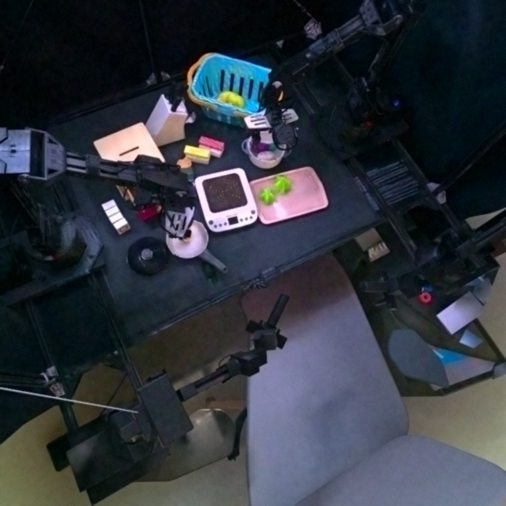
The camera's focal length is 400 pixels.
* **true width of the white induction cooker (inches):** 6.1
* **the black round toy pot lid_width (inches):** 4.6
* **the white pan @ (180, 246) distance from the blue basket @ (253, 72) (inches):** 23.3
